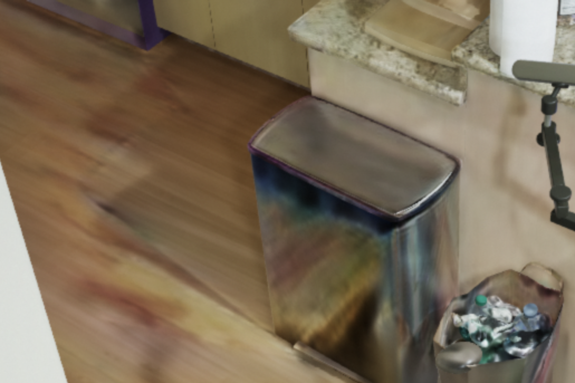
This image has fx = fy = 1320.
I'm about to grab the container @ (462,354). How wide is it? Give it in metres. -> Roughly 0.10m
Give the depth of the crushed bottle @ (542,322) relative to the camera. Give it in metres. -> Roughly 3.16m
Camera-to-container @ (462,354) range? Give it in metres. -> Roughly 3.02m
